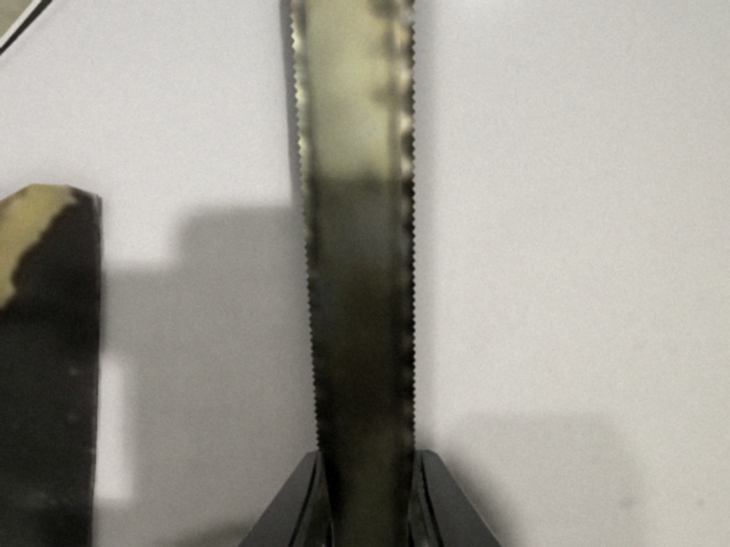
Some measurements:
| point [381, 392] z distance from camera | 8.8cm |
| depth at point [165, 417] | 11.5cm |
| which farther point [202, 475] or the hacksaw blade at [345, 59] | point [202, 475] |
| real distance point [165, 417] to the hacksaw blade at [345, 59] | 9.1cm |
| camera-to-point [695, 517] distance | 12.3cm |
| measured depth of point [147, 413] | 11.4cm |
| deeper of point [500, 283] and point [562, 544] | point [562, 544] |
